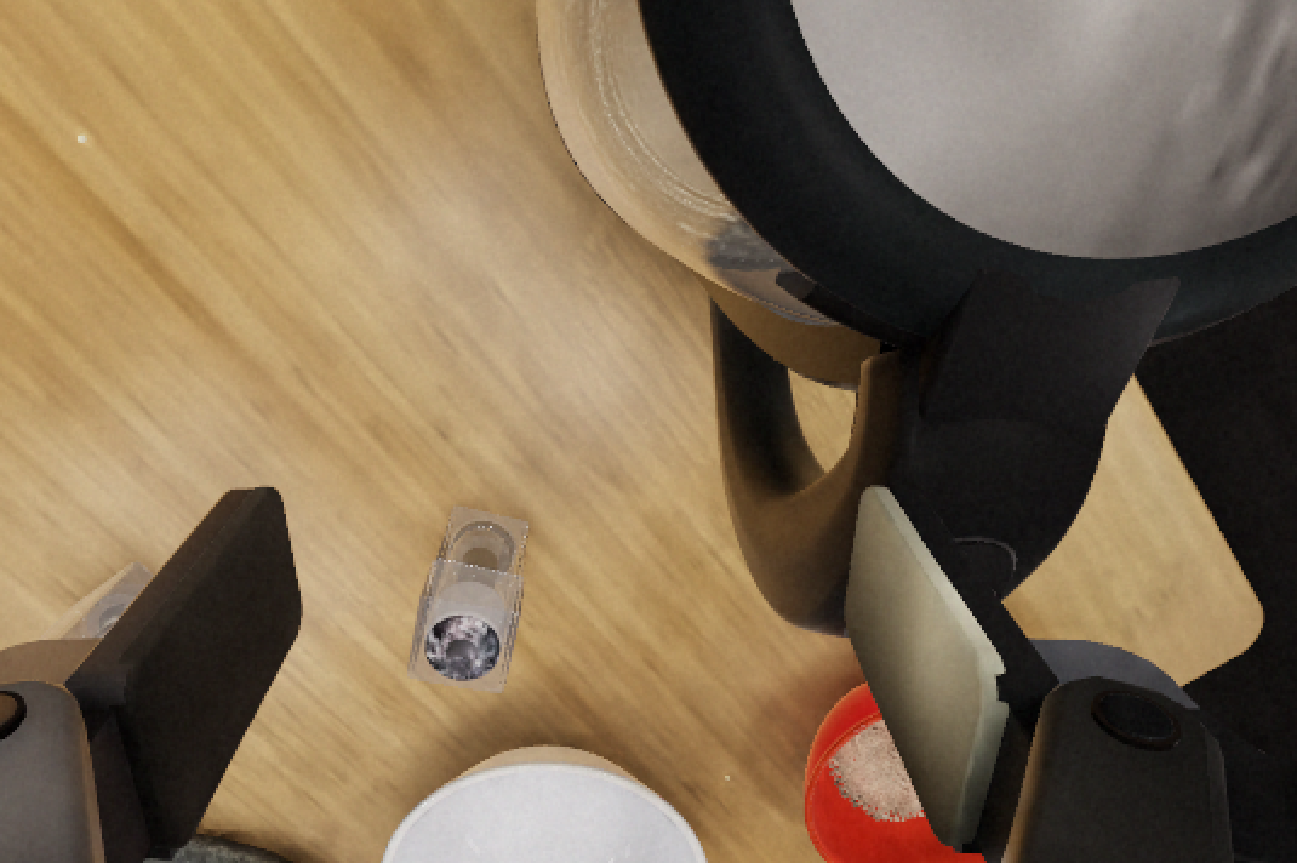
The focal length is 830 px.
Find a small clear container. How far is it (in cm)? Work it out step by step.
Location: (490, 573)
Edges: (422, 589), (520, 609)
Size in pixels = sqrt((520 - 422)^2 + (609 - 589)^2) = 100 px
Real size ≈ 3.7 cm
Distance = focal length * real size / size in pixels = 830 * 3.7 / 100 = 30.7 cm
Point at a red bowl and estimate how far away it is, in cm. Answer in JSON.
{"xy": [898, 861], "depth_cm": 40.1}
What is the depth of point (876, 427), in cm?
12.5
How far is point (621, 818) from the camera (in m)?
0.434
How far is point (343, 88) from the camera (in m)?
0.312
